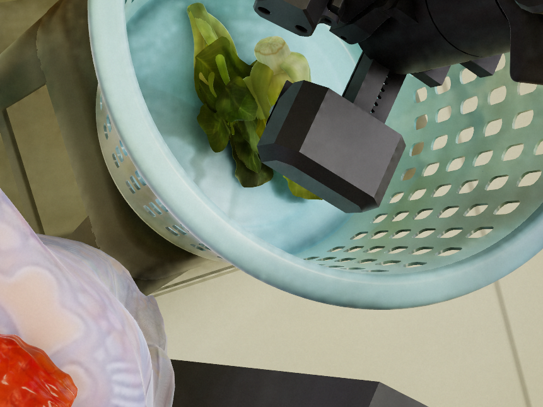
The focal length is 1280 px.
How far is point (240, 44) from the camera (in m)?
0.879
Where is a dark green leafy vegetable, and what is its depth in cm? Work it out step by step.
Position in the image: (213, 88)
Endpoints: (216, 19), (240, 183)
Apparent size = sqrt((240 - 216)^2 + (183 - 19)^2) = 166 px
Real size ≈ 11.2 cm
Depth = focal length * real size / apparent size = 1280 * 11.2 / 166 = 86.4 cm
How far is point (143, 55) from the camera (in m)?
0.856
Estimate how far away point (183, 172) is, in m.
0.589
